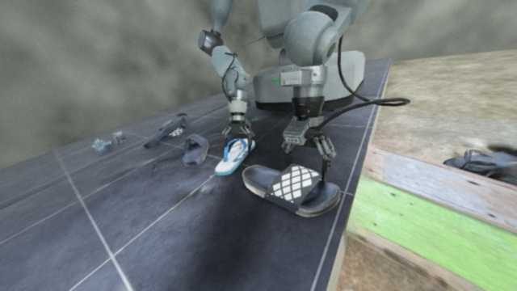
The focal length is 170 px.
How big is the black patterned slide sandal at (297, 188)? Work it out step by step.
Actual size: about 26.2 cm
Endpoints: (251, 166), (334, 206)
Apparent size = sqrt((334 - 251)^2 + (206 - 166)^2) = 92 px
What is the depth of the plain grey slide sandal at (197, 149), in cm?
82.0
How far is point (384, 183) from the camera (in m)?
0.444
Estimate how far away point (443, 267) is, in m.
0.295
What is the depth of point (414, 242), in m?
0.329
